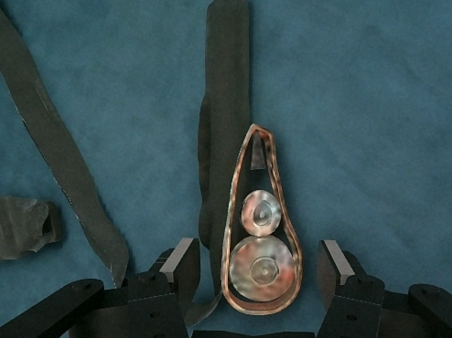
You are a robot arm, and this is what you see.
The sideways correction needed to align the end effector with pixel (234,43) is 0.012 meters to the left.
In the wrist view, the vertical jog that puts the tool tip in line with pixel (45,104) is 0.070 meters up.
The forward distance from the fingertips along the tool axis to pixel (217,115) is 0.035 meters.
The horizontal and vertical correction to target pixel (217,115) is 0.021 meters to the left and 0.064 meters up.
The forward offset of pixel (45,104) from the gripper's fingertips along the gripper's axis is 0.072 meters.
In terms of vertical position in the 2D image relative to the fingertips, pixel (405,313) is further down.
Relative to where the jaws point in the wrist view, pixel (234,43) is 0.097 meters up.
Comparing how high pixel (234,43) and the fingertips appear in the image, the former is higher.
